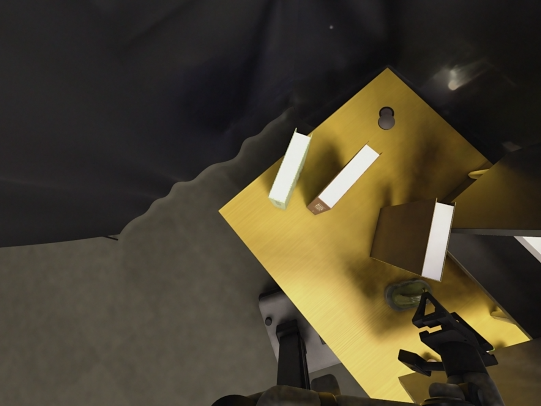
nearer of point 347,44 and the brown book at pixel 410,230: The brown book at pixel 410,230
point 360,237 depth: 69.9 cm
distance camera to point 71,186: 94.3 cm
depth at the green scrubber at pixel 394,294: 64.8 cm
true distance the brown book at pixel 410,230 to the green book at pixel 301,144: 33.6 cm
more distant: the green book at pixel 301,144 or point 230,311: Point 230,311
